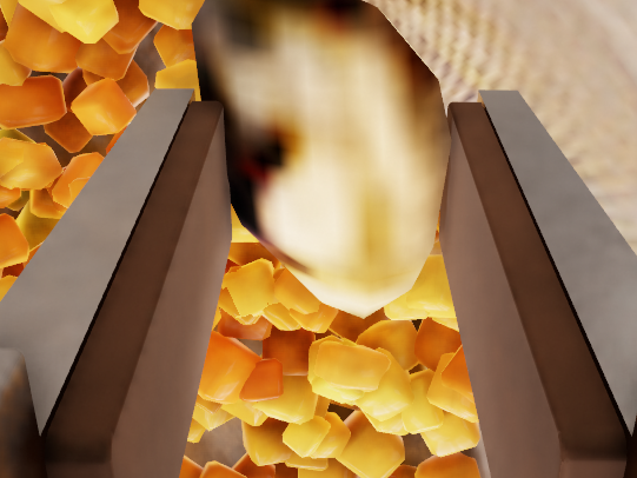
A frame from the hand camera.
Compare the depth of the point at (x=297, y=7) and the point at (x=477, y=20). Which is farther?
the point at (x=477, y=20)
Depth of the point at (x=132, y=139) from the viewer?
around 70 mm
How far does the point at (x=635, y=147) lie from the point of view of this shot?
around 107 mm
